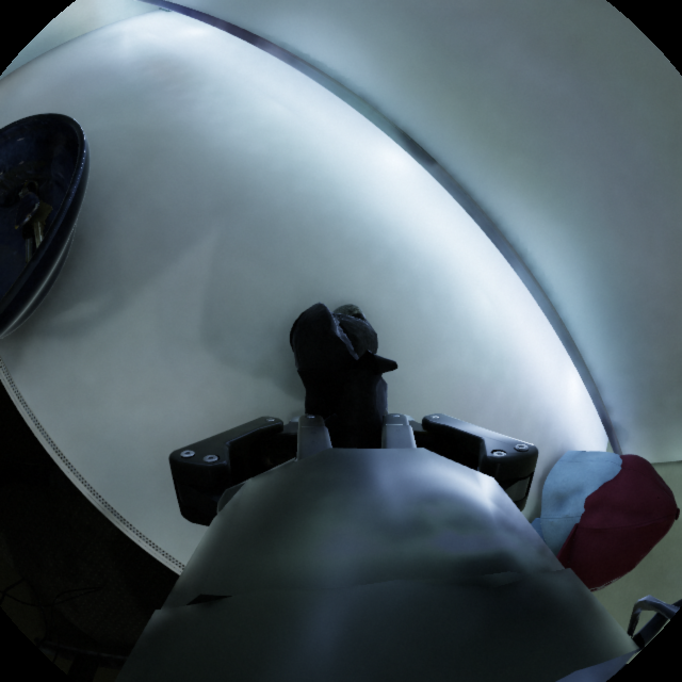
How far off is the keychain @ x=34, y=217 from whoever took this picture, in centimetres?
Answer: Approximately 12 centimetres
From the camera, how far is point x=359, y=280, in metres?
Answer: Approximately 0.24 metres
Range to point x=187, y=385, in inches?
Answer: Approximately 7 inches
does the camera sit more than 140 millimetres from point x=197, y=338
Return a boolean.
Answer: True
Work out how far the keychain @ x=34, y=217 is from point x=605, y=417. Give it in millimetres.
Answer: Approximately 669 millimetres
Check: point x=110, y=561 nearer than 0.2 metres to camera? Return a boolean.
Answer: False
